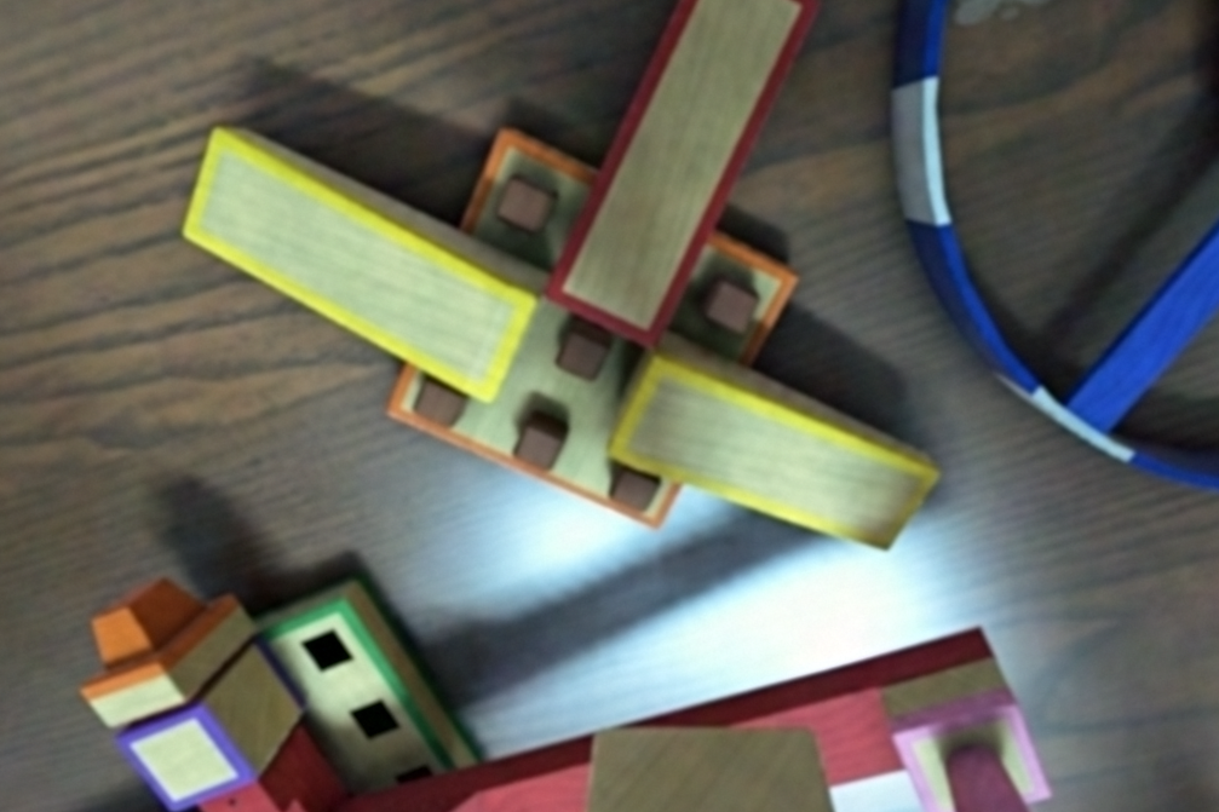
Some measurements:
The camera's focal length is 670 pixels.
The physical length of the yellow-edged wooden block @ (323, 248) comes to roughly 3.9 inches.
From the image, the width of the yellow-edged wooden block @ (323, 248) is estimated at 1.5 inches.
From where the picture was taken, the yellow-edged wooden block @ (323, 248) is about 6.8 inches away.
